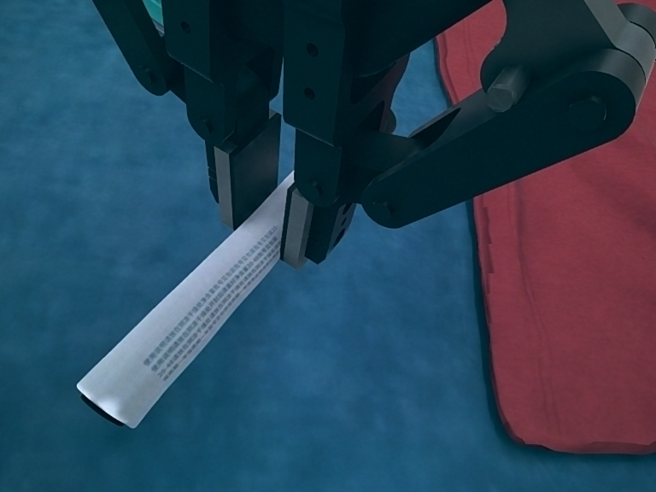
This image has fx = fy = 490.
camera-to-point (377, 181) distance: 11 centimeters
point (631, 216) depth: 26 centimeters
line length point (391, 27) to point (629, 319): 20 centimeters
viewer distance to point (350, 30): 8 centimeters
point (391, 27) observed depth: 8 centimeters
point (564, 29) → point (350, 30) length: 3 centimeters
depth to point (564, 29): 7 centimeters
Distance (point (295, 248), point (377, 181)): 5 centimeters
